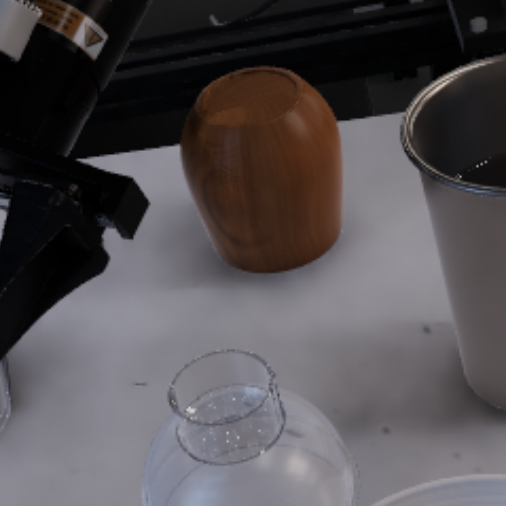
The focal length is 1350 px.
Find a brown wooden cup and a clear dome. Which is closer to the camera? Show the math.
Brown wooden cup: pixel (257, 132), depth ≈ 60.1 cm
Clear dome: pixel (236, 492), depth ≈ 48.4 cm
Depths: 48.4 < 60.1
Closer to the camera: clear dome
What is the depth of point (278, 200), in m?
0.612
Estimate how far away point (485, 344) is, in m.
0.527
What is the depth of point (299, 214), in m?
0.622
